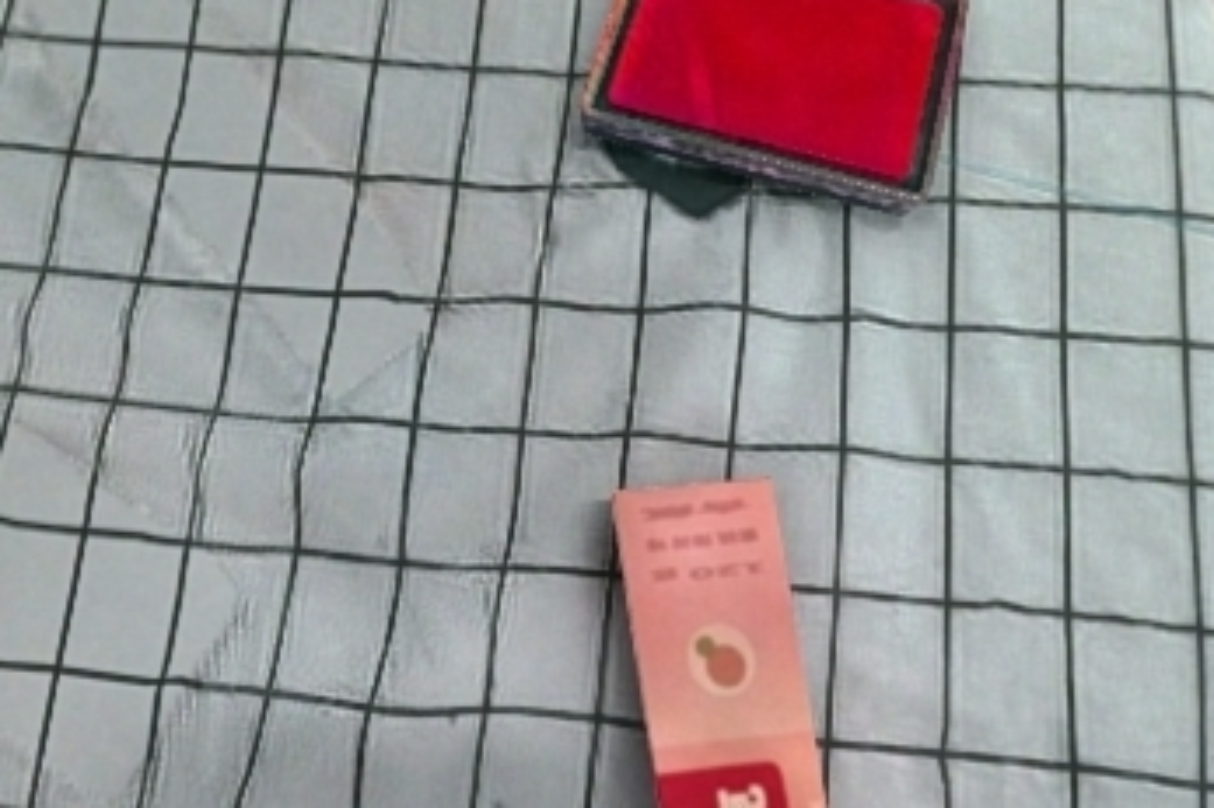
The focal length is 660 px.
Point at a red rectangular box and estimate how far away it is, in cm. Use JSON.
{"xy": [739, 78], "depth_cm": 23.8}
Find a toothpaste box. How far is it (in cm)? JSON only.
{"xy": [757, 802], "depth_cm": 18.4}
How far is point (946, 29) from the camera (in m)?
0.241
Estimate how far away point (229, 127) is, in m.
0.255
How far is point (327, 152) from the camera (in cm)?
25.3
